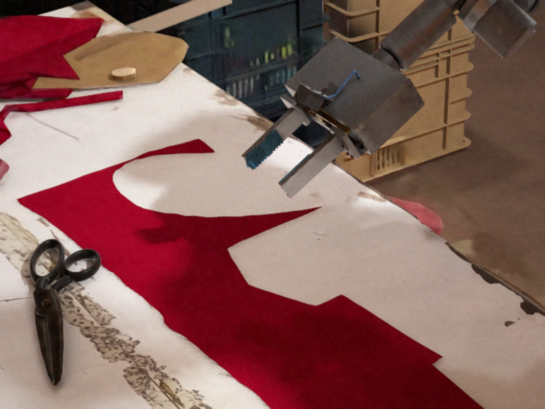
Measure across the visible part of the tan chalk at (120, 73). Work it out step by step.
Real span: about 3.4 cm
Edge pixels: (112, 73), (135, 73)
Span in pixels = 135 - 112 = 23 px
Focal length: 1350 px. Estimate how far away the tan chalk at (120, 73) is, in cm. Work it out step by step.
Distance = focal length * real span / span in pixels = 1350 * 3.4 / 23 = 199.6 cm
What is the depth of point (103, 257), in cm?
156.2
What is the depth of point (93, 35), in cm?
211.2
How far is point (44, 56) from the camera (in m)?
2.033
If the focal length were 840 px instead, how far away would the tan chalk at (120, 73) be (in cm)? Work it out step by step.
Distance = focal length * real span / span in pixels = 840 * 3.4 / 23 = 124.2 cm
